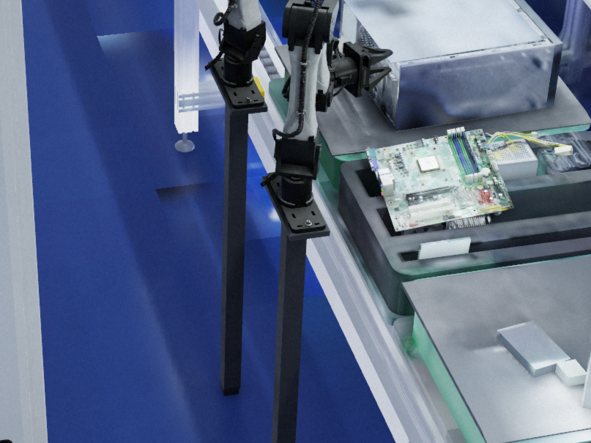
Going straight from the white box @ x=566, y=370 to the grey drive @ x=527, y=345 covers 0.3 ft.
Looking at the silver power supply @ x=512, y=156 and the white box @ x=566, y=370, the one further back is the silver power supply.
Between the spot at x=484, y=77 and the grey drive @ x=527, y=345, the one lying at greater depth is the spot at x=484, y=77.
